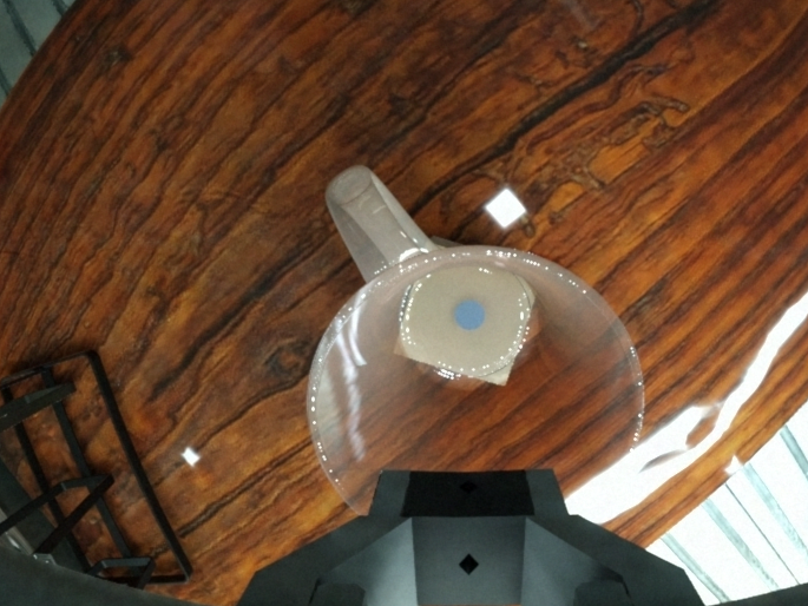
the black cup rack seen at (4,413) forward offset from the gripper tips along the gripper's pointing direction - 193 mm
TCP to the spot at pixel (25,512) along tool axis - 172 mm
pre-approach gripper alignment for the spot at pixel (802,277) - 238 mm to the right / 10 mm up
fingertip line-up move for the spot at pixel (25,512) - 340 mm to the left / 163 mm down
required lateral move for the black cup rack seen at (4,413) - left
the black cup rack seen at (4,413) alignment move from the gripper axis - 357 mm to the left / 89 mm down
